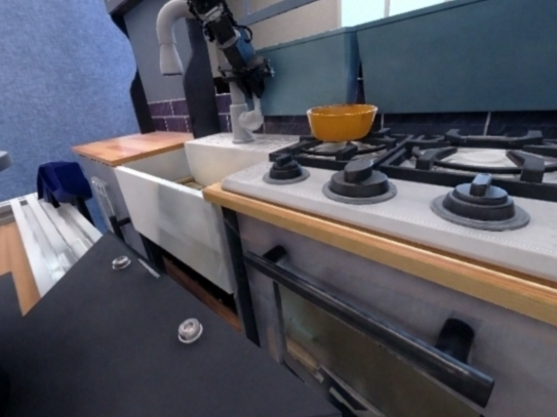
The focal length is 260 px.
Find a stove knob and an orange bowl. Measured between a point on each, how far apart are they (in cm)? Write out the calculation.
Stove knob: pixel (360, 175), depth ≈ 19.6 cm
Orange bowl: pixel (329, 129), depth ≈ 29.5 cm
Difference across the image ≈ 5.9 cm
Depth difference = 29.5 - 19.6 = 9.9 cm
Straight-line distance = √(difference across the image² + depth difference²) = √(5.9² + 9.9²) = 11.5 cm
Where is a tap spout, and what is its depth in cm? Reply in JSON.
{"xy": [168, 66], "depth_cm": 41.7}
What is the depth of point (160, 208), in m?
0.417
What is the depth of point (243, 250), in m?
0.347
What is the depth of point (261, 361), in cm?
7.3
